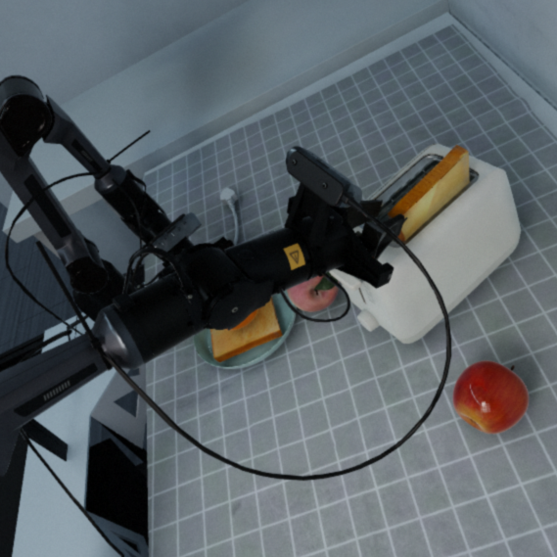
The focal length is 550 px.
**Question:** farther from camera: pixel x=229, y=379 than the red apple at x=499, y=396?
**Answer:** yes

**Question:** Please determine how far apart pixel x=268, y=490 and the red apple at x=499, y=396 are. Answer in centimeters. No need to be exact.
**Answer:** 32 cm

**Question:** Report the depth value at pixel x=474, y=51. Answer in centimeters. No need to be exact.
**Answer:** 110 cm

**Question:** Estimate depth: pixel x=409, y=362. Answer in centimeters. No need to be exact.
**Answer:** 73 cm

